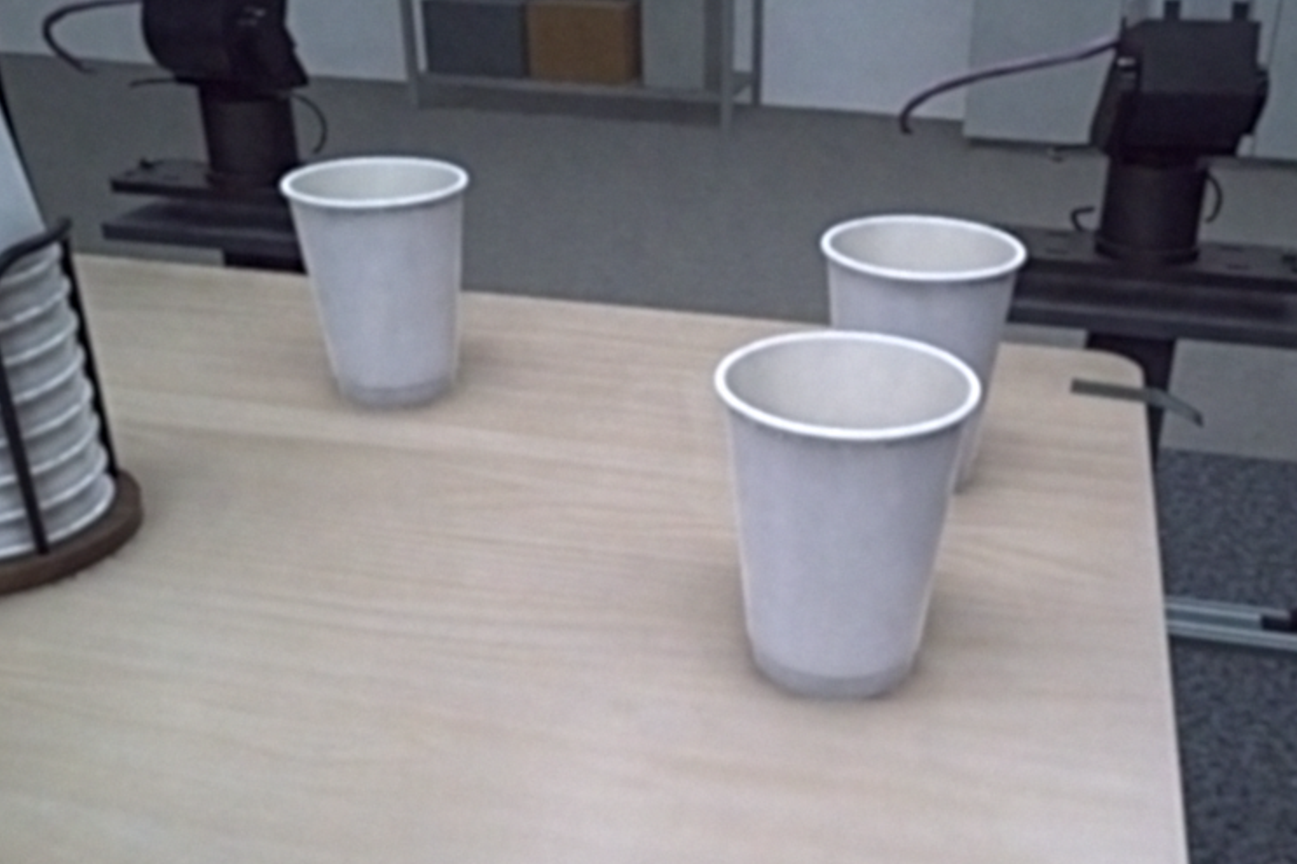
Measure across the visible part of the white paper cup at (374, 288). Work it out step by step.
Physical size ≈ 13.1 cm
Opposite edges: (374, 159), (374, 406)
Size in pixels = 406 - 159 = 247 px
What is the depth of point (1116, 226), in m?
0.83
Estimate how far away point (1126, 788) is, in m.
0.44
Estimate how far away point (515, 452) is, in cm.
64.8
